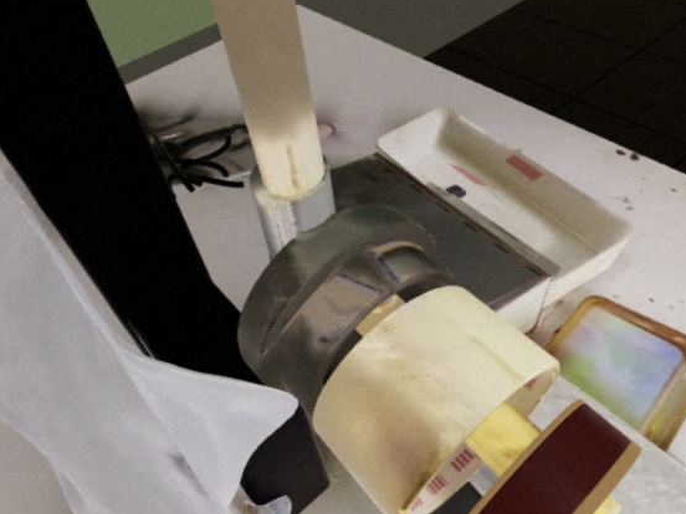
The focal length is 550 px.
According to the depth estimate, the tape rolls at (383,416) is 7.3 inches from the camera.
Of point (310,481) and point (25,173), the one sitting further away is point (310,481).
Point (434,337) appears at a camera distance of 7.5 inches.
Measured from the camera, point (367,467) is 7.6 inches away.
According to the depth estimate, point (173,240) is 10.3 inches from the camera.
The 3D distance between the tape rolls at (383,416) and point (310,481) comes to 6.0 inches.
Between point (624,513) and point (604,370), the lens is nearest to point (624,513).
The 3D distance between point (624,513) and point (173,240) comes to 9.7 inches.
